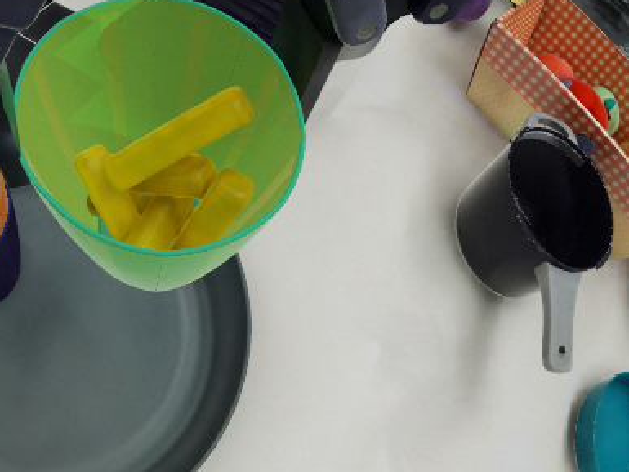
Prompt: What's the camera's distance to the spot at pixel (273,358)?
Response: 0.305 m

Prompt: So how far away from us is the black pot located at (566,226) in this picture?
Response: 0.396 m

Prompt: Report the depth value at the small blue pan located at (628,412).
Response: 0.383 m

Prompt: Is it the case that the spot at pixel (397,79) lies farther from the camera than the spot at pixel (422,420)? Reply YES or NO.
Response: YES

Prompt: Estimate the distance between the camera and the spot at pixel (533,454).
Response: 0.337 m

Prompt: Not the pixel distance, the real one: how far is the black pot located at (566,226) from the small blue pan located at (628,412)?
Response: 0.186 m

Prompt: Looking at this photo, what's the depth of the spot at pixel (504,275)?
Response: 0.350 m

